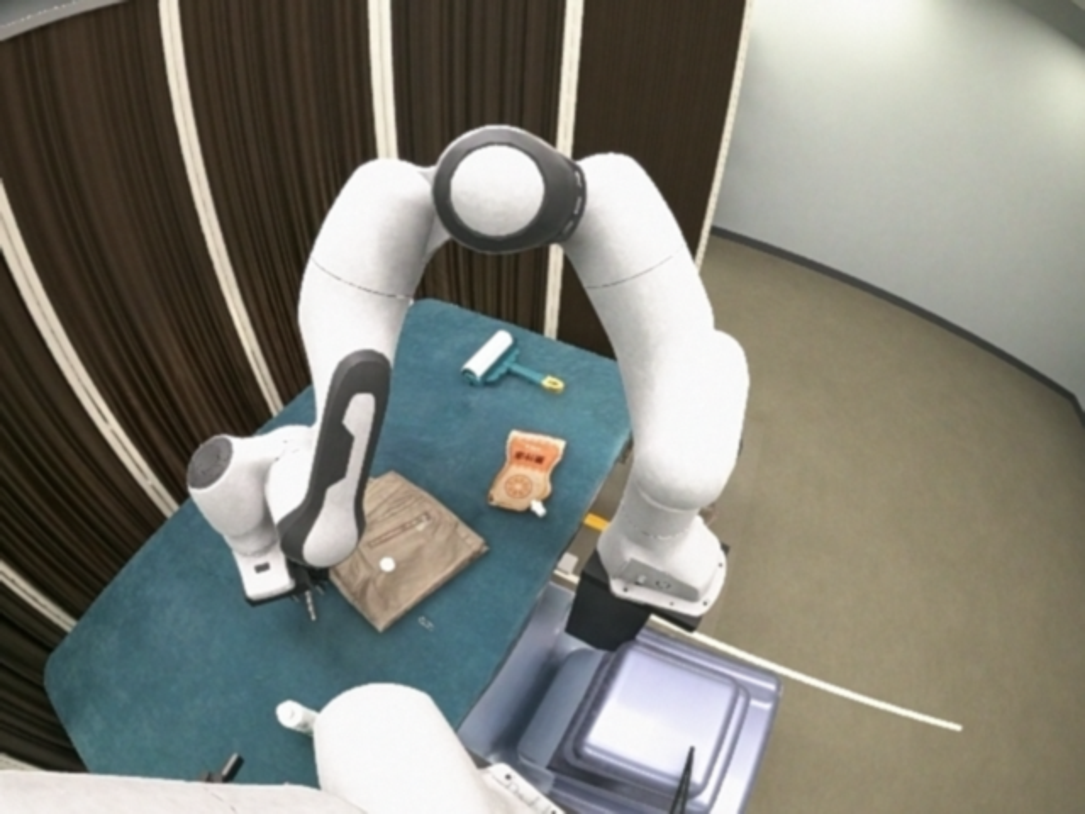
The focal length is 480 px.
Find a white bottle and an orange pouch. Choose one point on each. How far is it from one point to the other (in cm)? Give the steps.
White bottle: pixel (294, 713), depth ≈ 46.7 cm
Orange pouch: pixel (528, 480), depth ≈ 86.1 cm
Difference across the image ≈ 38.9 cm
Depth difference = 86.1 − 46.7 = 39.4 cm
Distance = √(difference across the image² + depth difference²) = √(38.9² + 39.4²) = 55.4 cm
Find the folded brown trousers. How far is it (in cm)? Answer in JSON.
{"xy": [422, 565], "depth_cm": 72.5}
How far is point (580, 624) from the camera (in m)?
0.920
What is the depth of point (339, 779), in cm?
21.5
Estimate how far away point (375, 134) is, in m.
1.103
